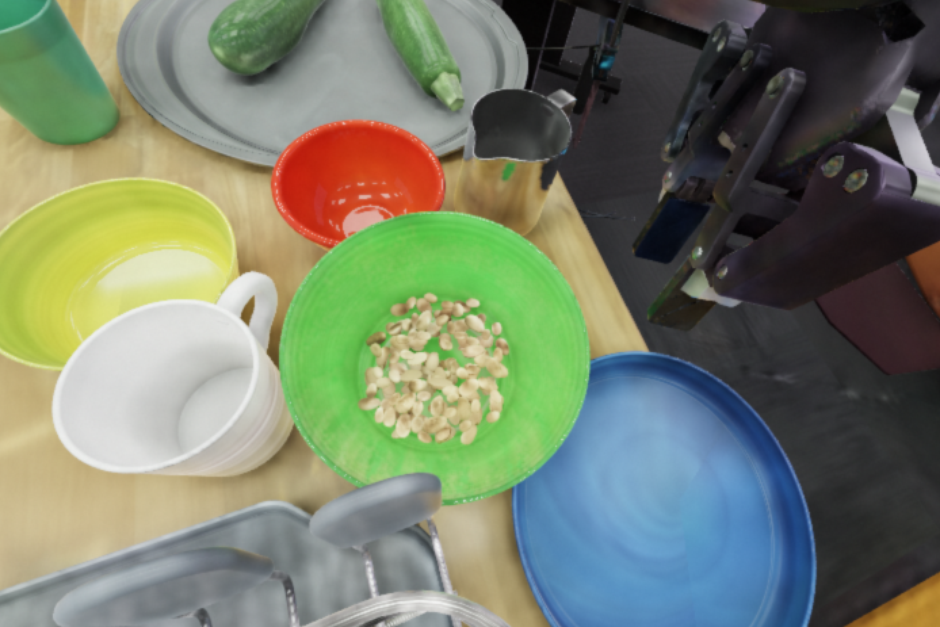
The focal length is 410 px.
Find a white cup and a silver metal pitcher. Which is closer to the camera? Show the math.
White cup: pixel (178, 393), depth: about 23.1 cm
Silver metal pitcher: pixel (503, 155), depth: about 33.8 cm
Depths: 23.1 < 33.8
Answer: white cup
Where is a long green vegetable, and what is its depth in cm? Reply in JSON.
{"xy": [239, 38], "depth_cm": 32.8}
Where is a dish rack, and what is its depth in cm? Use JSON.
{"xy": [190, 580], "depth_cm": 11.0}
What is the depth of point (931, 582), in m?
1.027
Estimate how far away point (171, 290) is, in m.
0.268
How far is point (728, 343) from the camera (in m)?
1.242
